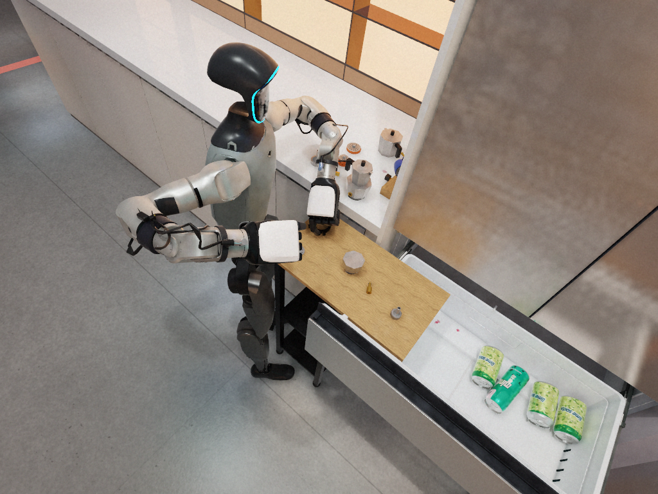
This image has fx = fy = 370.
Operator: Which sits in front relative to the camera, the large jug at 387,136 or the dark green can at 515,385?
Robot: The dark green can.
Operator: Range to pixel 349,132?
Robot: Around 139.4 cm.
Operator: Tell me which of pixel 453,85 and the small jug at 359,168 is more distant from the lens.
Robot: The small jug at 359,168.
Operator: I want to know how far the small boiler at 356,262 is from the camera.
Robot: Around 105.0 cm.
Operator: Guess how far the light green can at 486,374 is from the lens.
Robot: Around 106.4 cm.
